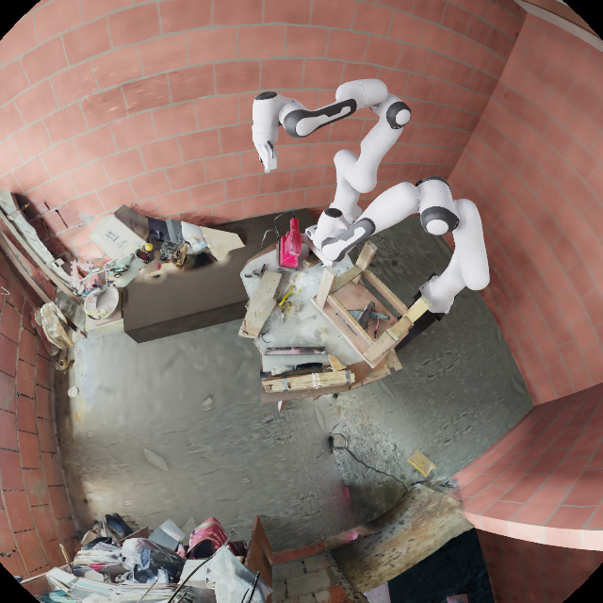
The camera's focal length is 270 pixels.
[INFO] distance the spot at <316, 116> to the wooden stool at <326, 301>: 68.4 centimeters
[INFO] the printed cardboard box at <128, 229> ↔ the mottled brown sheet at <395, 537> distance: 255.5 centimeters
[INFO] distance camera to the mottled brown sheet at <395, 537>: 111.6 centimeters
